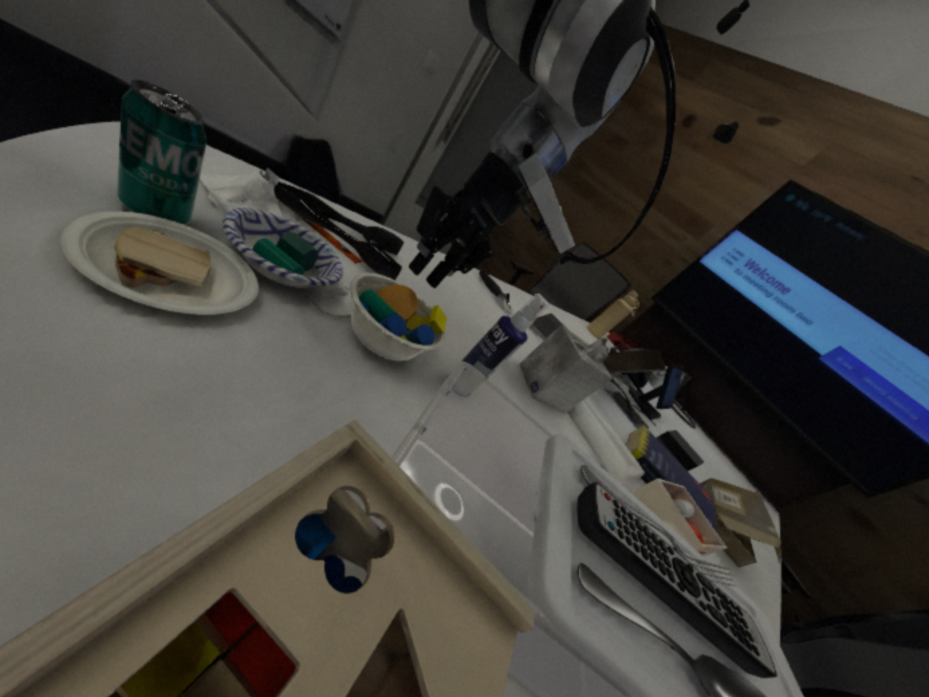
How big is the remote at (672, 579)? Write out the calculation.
Real size ≈ 21.2 cm
Opposite edges: (577, 497), (775, 669)
Apparent size = sqrt((775 - 577)^2 + (669 - 497)^2) = 262 px
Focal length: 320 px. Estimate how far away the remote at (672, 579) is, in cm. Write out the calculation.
Depth = focal length * real size / apparent size = 320 * 21.2 / 262 = 25.9 cm
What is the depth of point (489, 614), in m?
0.162
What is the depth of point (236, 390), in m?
0.299
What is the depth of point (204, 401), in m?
0.276
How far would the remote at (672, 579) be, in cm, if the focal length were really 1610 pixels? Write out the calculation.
Depth = focal length * real size / apparent size = 1610 * 21.2 / 262 = 130.3 cm
